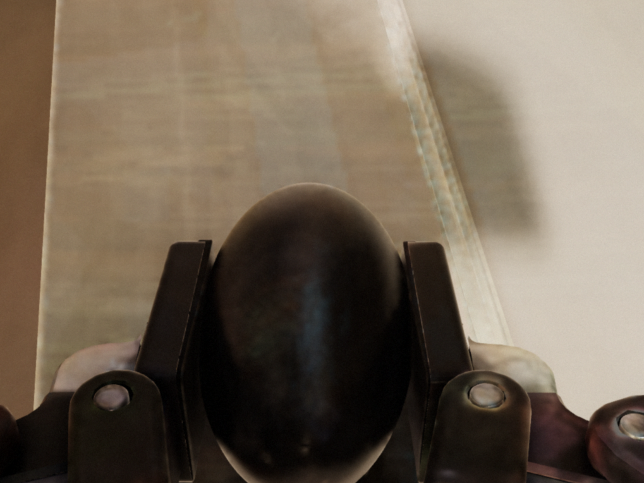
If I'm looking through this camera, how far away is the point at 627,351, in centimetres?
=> 23.2 cm
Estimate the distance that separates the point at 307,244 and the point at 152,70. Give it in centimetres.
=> 15.0 cm
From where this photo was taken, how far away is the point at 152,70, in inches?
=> 11.1 in
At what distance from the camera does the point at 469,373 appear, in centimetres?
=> 13.0 cm
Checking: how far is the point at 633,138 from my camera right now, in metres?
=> 0.280 m
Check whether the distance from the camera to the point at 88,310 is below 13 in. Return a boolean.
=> True
